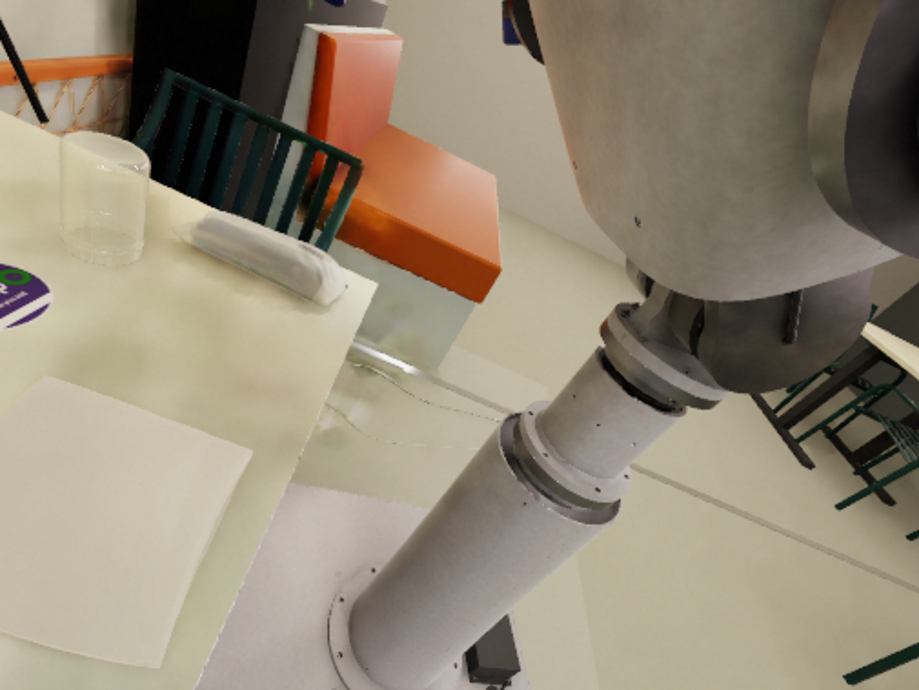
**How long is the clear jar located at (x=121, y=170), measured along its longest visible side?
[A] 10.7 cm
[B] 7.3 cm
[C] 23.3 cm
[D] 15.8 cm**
[D] 15.8 cm

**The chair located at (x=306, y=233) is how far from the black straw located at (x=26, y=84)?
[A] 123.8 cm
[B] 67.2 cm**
[B] 67.2 cm

